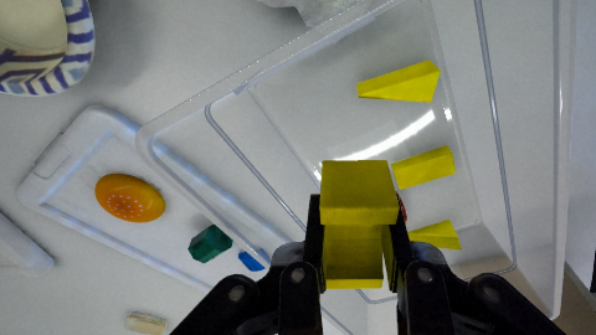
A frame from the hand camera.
Prompt: I'm trying to tell which is farther from the camera, the green block near (219,242) or the yellow block near (428,164).
Response: The green block.

Prompt: How distant is the yellow block near (428,164) from the spot at (119,233)?
Response: Roughly 394 mm.

Prompt: Need depth of the spot at (196,267) from the camera.
Response: Roughly 420 mm.

Prompt: Is the spot at (119,233) nearer the camera than the spot at (324,321), or is it the reverse?
Response: The spot at (119,233).

Prompt: Depth to the spot at (90,272), please.
Response: Roughly 463 mm.

Prompt: in the picture how much farther away the spot at (29,330) is than the spot at (428,164)
Response: Roughly 379 mm.

Prompt: How far back from the lens is the spot at (477,326)?
Response: Roughly 72 mm.

Prompt: Give an estimate of the distance between the green block near (219,242) and the spot at (324,321).
Response: Roughly 322 mm.

